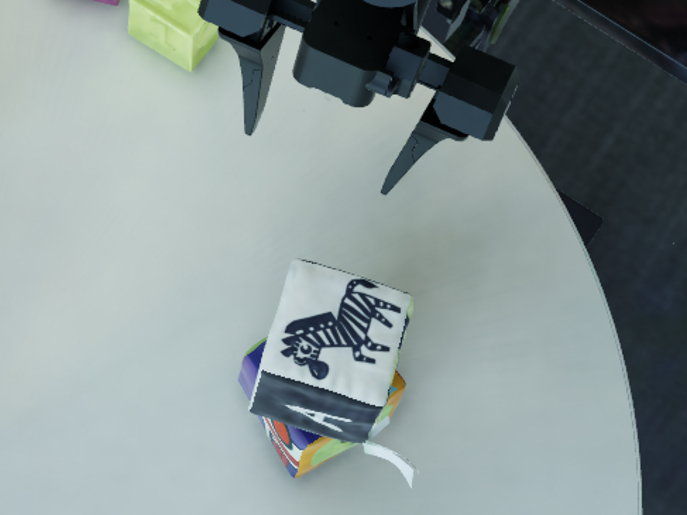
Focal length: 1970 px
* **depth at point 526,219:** 1.39 m.
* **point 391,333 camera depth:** 1.18 m.
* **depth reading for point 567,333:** 1.37 m.
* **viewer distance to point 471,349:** 1.35 m.
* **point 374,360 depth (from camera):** 1.17 m.
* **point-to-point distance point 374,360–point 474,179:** 0.27 m.
